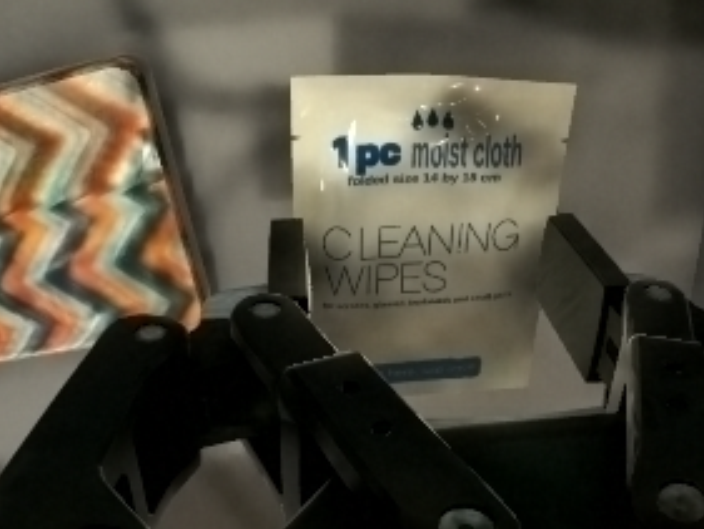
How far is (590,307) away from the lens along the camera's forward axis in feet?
0.470

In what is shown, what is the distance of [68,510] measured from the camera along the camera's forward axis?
0.080 meters

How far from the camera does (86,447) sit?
3.57 inches

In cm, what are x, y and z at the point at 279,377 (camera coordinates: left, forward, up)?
(1.0, 10.5, -1.6)

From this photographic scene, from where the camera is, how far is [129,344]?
0.368 ft

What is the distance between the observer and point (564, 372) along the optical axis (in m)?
0.255

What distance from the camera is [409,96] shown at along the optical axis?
15.3 centimetres

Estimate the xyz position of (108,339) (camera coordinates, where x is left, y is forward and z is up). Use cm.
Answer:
(3.8, 11.3, -1.2)

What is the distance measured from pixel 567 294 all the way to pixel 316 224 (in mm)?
55

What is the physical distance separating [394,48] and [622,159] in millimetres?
79

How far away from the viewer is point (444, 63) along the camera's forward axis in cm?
20.3

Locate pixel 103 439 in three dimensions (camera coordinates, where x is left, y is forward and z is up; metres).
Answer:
(0.032, 0.092, -0.023)

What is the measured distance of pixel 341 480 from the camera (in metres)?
0.091

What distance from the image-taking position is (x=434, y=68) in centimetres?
20.3
